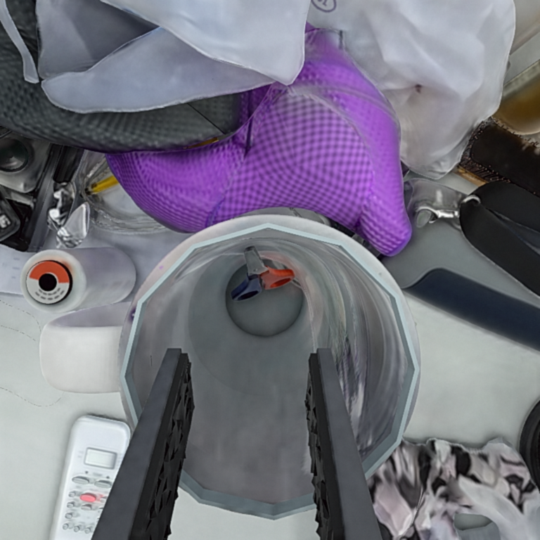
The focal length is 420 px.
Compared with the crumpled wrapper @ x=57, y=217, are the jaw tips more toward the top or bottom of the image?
Bottom.

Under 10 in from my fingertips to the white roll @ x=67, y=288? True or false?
True.

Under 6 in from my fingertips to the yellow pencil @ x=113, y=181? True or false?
False.

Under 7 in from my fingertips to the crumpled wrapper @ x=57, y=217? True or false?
False.

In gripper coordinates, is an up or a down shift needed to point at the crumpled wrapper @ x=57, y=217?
Down.

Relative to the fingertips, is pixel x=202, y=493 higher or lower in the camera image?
Lower.

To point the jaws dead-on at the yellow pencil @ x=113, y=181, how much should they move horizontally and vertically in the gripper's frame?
Left 5.2 in, then down 0.9 in.

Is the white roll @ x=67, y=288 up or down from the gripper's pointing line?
Down.

